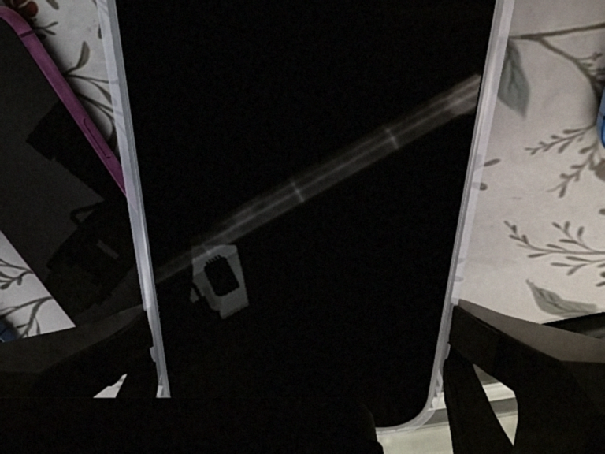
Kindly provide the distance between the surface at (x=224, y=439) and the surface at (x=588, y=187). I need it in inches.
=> 6.7
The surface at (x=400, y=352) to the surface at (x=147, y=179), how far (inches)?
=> 3.0
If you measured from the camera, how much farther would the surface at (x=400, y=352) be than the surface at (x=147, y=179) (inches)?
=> 1.0
